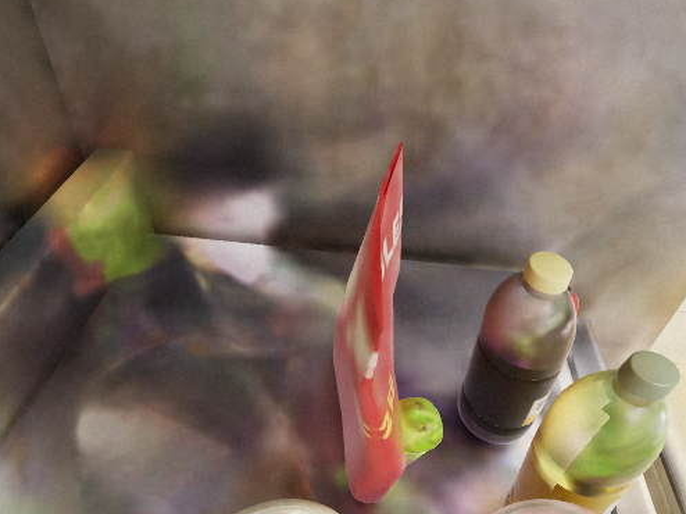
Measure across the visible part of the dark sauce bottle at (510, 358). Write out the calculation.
True size ≈ 8.8 cm
Edges: (473, 346), (559, 374)
Size in the image = sqrt((559 - 473)^2 + (374 - 346)^2) = 90 px
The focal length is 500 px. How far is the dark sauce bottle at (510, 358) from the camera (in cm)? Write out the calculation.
Depth = focal length * true size / size in the image = 500 * 8.8 / 90 = 48.9 cm
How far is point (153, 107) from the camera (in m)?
0.663
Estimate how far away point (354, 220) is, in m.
0.772
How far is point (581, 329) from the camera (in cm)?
84.7
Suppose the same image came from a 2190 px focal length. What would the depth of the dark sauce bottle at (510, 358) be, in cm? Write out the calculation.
Depth = focal length * true size / size in the image = 2190 * 8.8 / 90 = 214.1 cm
